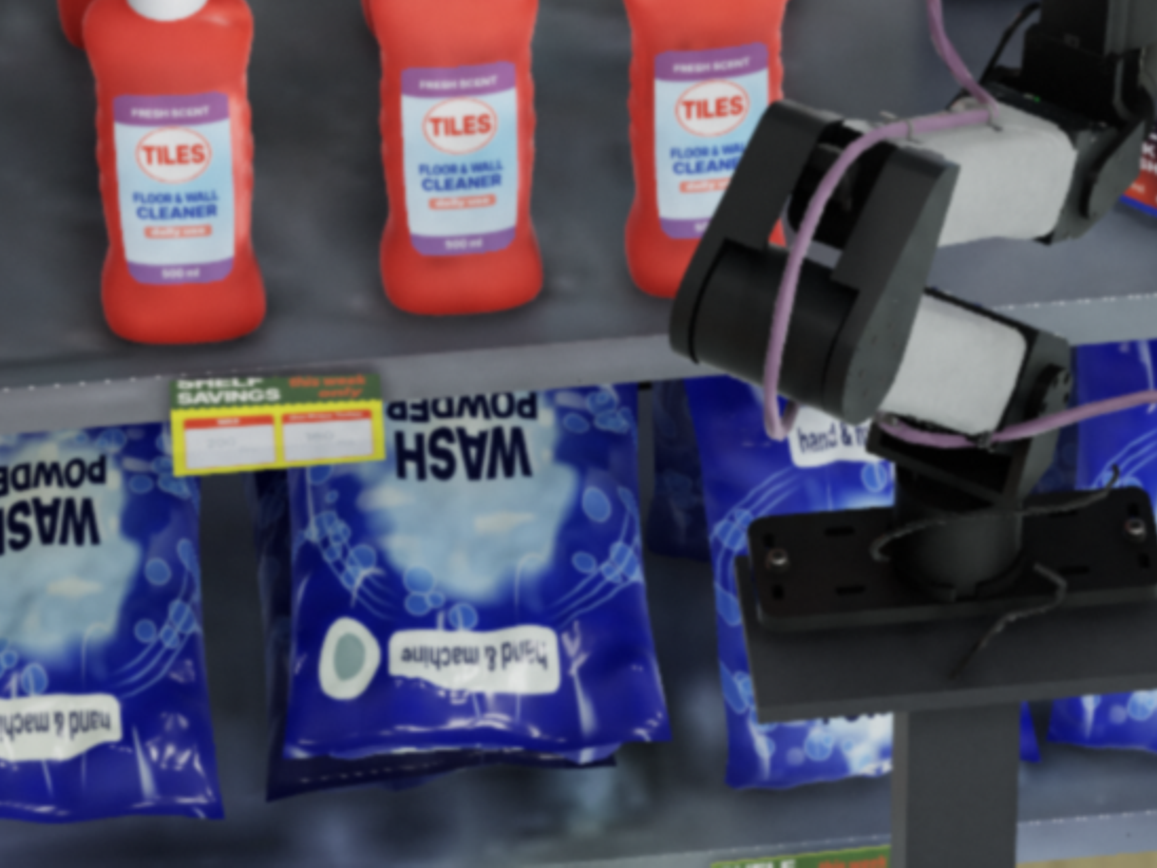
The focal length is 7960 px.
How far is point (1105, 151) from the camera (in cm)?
378.8
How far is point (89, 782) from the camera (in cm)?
421.3
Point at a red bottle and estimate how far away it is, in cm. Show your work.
Position in the image: (201, 231)
Edges: (99, 164), (253, 156)
Size in pixels = √((253 − 99)² + (164 − 156)²) = 154 px
Physical size ≈ 7.6 cm
Depth = focal length × physical size ÷ size in pixels = 7960 × 7.6 ÷ 154 = 392.8 cm
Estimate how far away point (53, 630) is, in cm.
424.3
